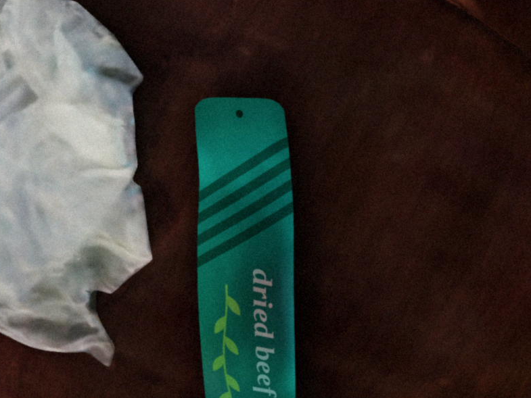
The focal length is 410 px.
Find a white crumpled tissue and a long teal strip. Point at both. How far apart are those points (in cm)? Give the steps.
White crumpled tissue: at (95, 244), depth ≈ 15.1 cm
Long teal strip: at (225, 132), depth ≈ 14.5 cm
Offset across the image ≈ 6.7 cm
Depth offset = 15.1 − 14.5 = 0.6 cm
Total distance = √(offset across the image² + depth offset²) = √(6.7² + 0.6²) = 6.7 cm
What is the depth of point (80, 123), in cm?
14.1
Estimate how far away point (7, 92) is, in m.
0.15
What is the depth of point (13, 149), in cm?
14.4
